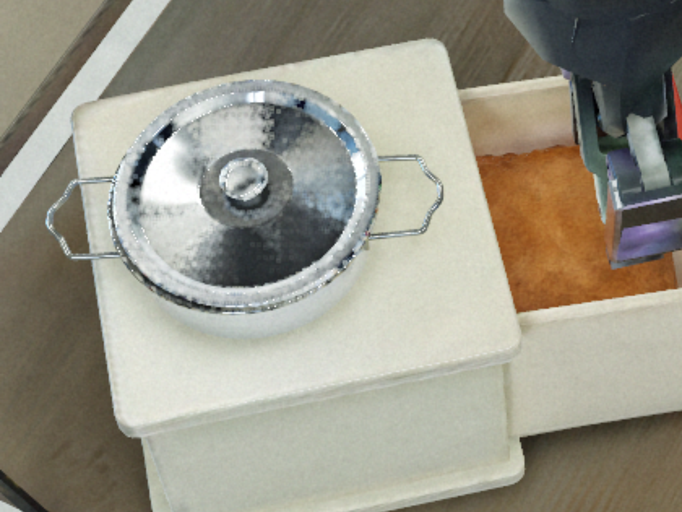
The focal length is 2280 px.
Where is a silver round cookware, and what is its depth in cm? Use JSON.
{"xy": [190, 199], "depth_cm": 82.9}
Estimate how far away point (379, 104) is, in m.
0.889
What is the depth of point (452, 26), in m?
1.048
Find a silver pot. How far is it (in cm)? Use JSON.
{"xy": [249, 325], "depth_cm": 82.1}
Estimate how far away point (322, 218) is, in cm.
82.4
